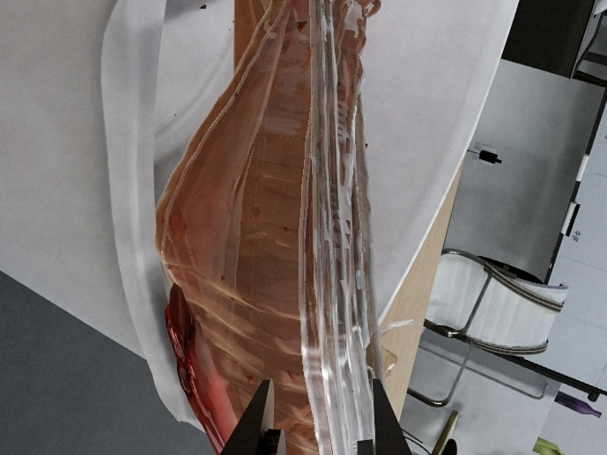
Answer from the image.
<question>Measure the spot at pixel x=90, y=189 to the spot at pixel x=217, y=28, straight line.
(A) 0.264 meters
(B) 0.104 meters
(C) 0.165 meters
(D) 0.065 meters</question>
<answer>(C) 0.165 meters</answer>
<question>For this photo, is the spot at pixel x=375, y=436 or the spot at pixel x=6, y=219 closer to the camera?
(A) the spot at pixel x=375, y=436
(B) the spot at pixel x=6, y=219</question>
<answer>(A) the spot at pixel x=375, y=436</answer>
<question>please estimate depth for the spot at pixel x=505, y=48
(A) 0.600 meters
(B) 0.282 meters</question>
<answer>(A) 0.600 meters</answer>
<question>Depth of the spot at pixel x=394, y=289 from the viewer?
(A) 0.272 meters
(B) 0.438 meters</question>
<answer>(A) 0.272 meters</answer>
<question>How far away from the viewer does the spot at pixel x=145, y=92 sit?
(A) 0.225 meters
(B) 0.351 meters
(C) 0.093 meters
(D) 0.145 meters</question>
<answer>(C) 0.093 meters</answer>
